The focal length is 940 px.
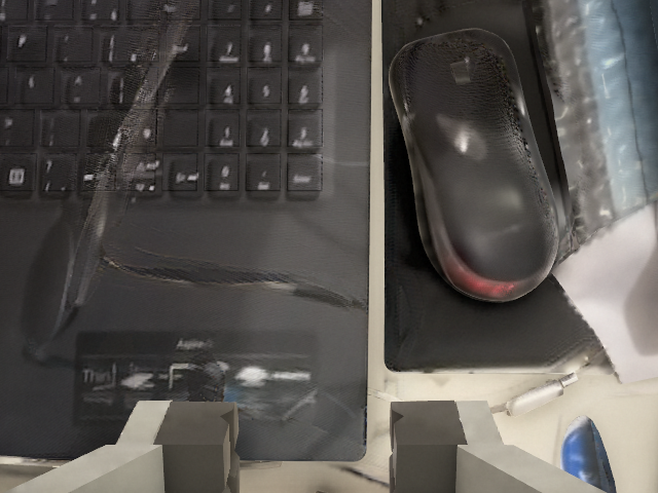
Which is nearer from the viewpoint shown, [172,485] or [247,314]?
[172,485]

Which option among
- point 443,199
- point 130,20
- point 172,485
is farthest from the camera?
point 130,20

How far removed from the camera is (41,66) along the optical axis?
39.1 centimetres

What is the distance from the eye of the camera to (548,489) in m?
0.11

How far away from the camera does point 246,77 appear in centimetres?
38.8

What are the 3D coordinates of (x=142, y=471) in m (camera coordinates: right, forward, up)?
(-0.024, 0.122, -0.029)

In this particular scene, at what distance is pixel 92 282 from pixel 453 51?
174 millimetres

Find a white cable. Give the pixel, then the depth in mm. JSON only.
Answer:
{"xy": [542, 391], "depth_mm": 376}

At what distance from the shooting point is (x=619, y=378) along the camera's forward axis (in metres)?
0.38

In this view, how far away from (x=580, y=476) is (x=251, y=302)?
0.15 metres

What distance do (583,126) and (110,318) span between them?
207mm

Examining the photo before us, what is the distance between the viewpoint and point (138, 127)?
0.39 m

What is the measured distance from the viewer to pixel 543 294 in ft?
1.27

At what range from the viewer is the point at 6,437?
1.216ft

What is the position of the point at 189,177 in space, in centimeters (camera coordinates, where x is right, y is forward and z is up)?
(-5.7, 38.2, 2.8)

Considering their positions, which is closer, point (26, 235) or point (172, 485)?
point (172, 485)

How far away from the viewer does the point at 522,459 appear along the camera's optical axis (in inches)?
4.71

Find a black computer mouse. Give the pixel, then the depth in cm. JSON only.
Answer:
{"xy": [473, 133], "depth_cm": 36.8}

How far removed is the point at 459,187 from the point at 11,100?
0.19 m
